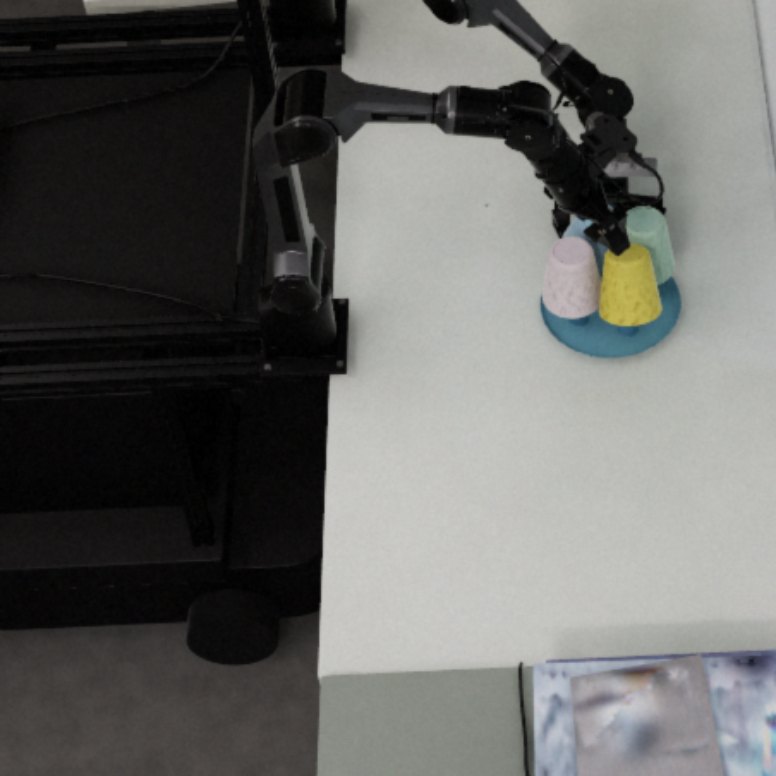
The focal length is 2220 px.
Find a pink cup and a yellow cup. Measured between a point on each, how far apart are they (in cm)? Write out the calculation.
Pink cup: at (572, 266), depth: about 278.9 cm
Yellow cup: at (627, 280), depth: about 278.6 cm
Offset across the image: about 7.1 cm
Depth offset = 278.9 - 278.6 = 0.3 cm
Distance = sqrt(offset across the image^2 + depth offset^2) = sqrt(7.1^2 + 0.3^2) = 7.1 cm
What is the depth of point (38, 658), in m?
3.484
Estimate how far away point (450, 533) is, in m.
2.704
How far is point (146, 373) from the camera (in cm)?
286.8
